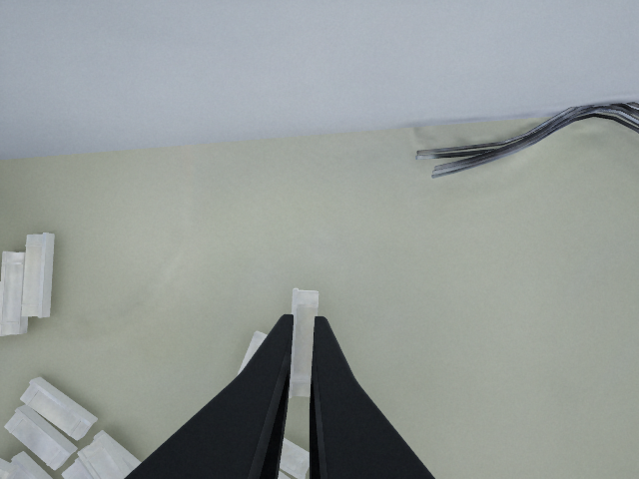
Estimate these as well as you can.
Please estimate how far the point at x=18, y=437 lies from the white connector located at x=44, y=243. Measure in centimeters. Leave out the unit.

6.8

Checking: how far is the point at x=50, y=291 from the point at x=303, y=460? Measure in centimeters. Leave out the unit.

11.2

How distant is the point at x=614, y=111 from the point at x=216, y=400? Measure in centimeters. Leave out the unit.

17.8

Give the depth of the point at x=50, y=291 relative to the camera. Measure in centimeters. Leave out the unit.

14.2

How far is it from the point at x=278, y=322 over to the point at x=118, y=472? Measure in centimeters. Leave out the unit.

8.5

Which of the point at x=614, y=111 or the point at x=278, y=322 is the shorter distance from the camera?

point at x=278, y=322

